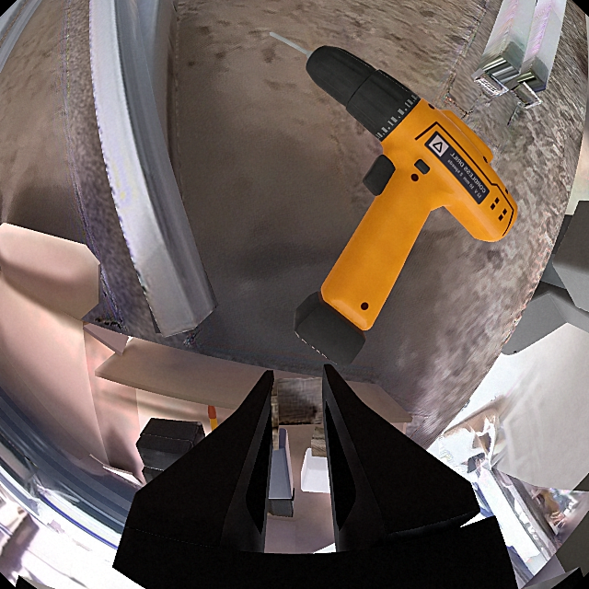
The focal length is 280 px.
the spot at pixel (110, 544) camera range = 10.0 in
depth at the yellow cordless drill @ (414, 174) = 6.1 in
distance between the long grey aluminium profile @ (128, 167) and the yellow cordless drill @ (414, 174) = 6.6 in
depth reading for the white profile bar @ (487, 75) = 5.4 in
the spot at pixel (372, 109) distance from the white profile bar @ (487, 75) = 4.7 in
